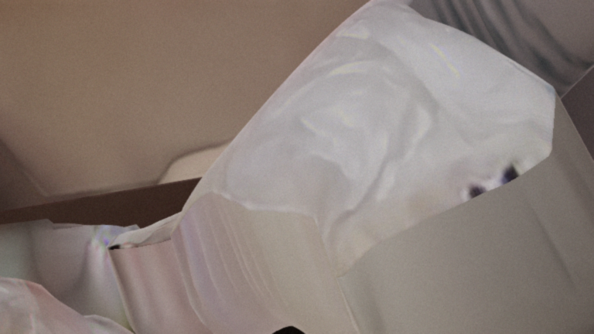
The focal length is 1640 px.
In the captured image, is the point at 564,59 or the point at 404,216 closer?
the point at 404,216

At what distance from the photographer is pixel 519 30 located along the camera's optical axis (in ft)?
4.94

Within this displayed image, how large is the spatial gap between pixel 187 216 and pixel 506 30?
1.402ft

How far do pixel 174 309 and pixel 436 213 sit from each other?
0.65 metres

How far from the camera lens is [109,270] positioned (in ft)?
6.66

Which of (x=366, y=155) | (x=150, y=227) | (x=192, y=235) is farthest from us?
(x=150, y=227)

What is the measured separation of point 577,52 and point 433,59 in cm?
13.1

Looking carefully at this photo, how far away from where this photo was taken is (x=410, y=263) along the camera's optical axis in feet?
4.46

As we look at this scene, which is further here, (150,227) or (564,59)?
(150,227)

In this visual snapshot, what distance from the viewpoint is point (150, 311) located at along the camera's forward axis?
77.74 inches

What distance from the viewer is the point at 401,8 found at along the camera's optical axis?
5.227ft

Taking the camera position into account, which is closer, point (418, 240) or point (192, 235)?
point (418, 240)

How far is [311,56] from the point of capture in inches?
64.90

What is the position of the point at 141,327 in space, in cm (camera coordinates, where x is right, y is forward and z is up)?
(-18.9, 199.6, -19.5)

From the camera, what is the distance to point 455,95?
4.812ft

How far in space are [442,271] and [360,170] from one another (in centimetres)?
13.1

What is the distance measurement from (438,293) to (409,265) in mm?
33

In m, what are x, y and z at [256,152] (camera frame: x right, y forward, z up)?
(-0.039, 1.562, 0.014)

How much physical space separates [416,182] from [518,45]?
0.20 metres

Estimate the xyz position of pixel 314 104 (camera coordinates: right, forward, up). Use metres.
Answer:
(0.016, 1.553, 0.059)

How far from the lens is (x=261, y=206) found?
1505 mm

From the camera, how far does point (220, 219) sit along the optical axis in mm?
1633

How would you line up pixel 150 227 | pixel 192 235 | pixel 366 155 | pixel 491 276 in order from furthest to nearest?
pixel 150 227 > pixel 192 235 > pixel 366 155 > pixel 491 276
